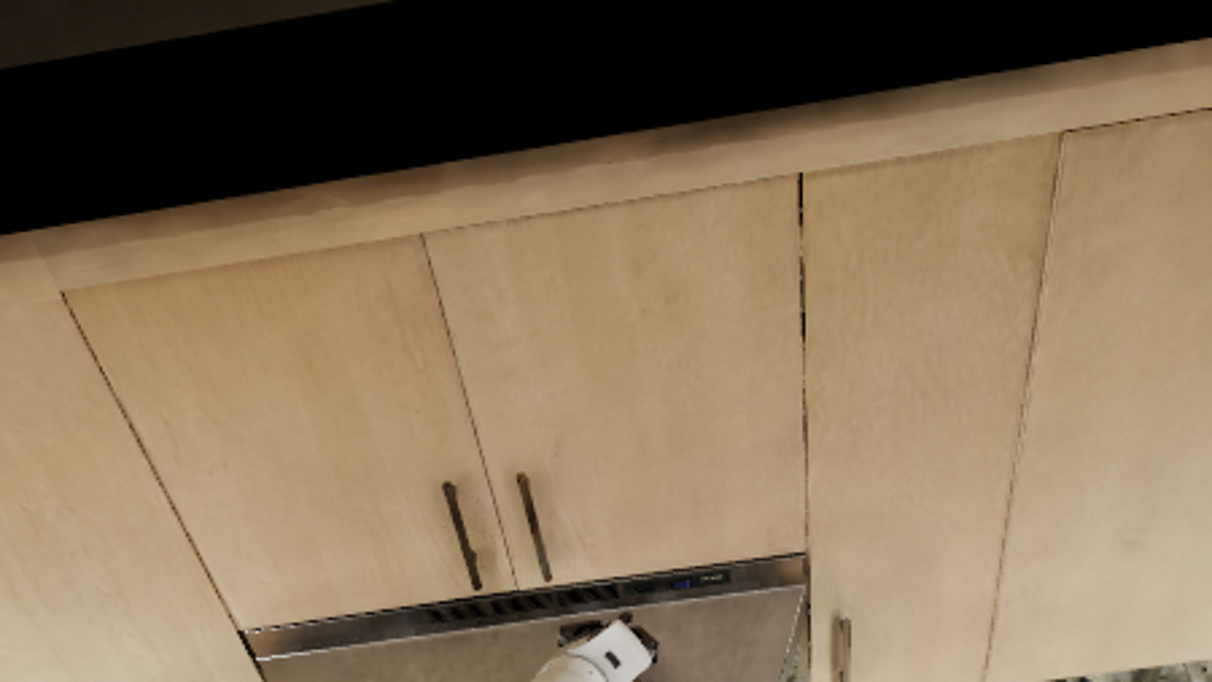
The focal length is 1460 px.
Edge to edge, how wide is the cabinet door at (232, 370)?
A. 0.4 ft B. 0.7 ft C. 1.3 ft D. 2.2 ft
C. 1.3 ft
